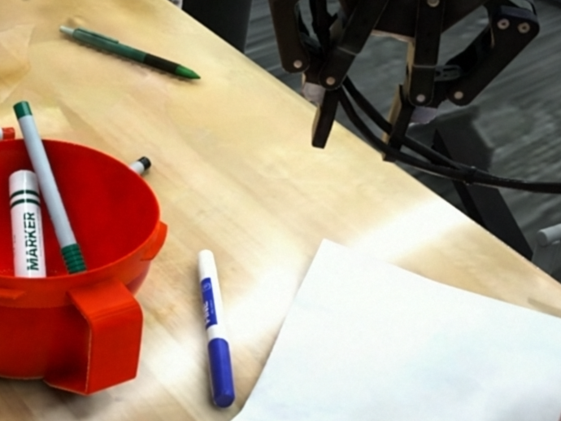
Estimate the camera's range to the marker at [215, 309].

71.7 centimeters

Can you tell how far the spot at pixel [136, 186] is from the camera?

69.7 centimeters

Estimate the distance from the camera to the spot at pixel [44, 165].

70.0 centimeters

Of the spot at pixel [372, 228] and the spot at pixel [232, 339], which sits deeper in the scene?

the spot at pixel [372, 228]

